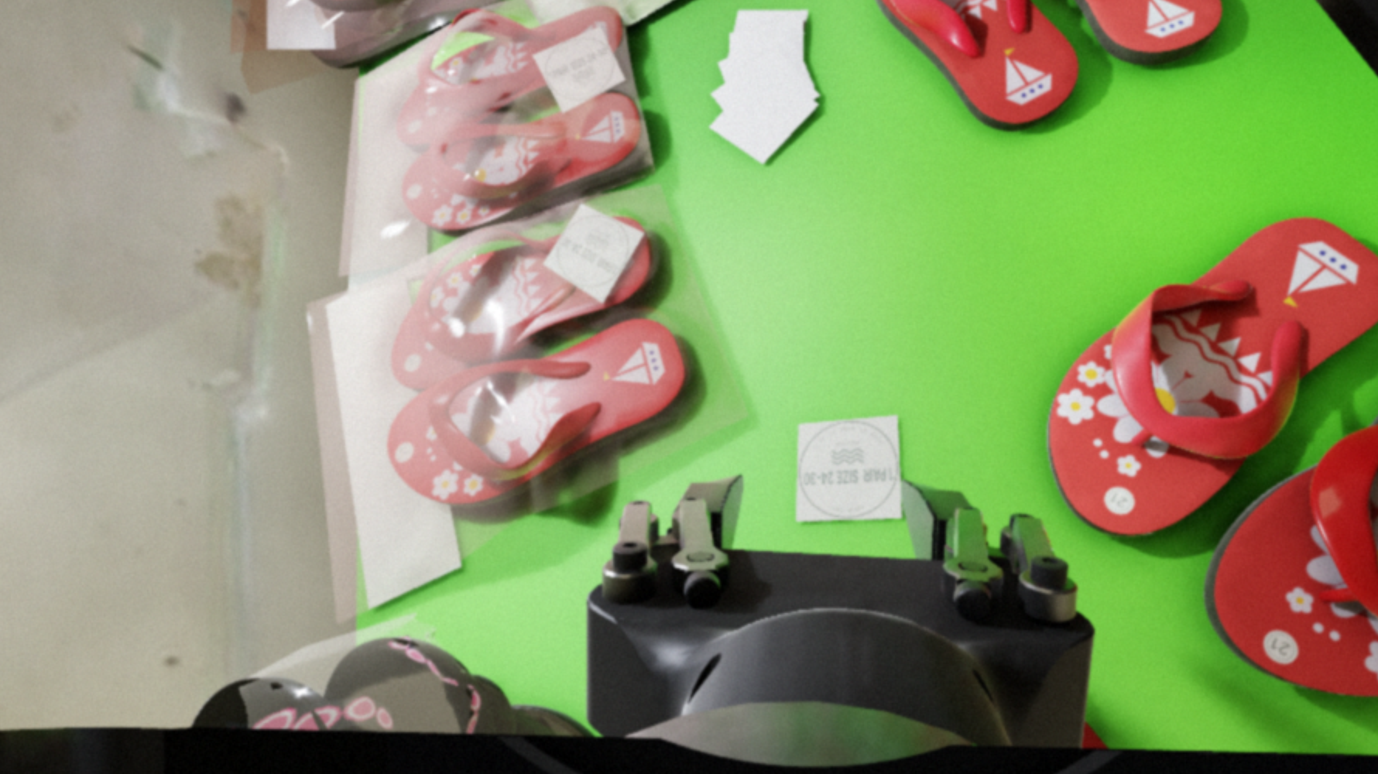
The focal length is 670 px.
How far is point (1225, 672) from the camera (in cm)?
26.2
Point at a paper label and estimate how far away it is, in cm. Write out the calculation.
Location: (867, 458)
Edge pixels: (797, 469), (899, 466)
Size in the image = sqrt((899 - 797)**2 + (469 - 466)**2) = 102 px
Actual size ~ 4.9 cm
Depth = focal length * actual size / size in the image = 670 * 4.9 / 102 = 32.2 cm
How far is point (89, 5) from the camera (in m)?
0.787
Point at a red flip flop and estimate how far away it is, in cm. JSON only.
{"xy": [1316, 579], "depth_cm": 24.7}
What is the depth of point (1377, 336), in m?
0.290
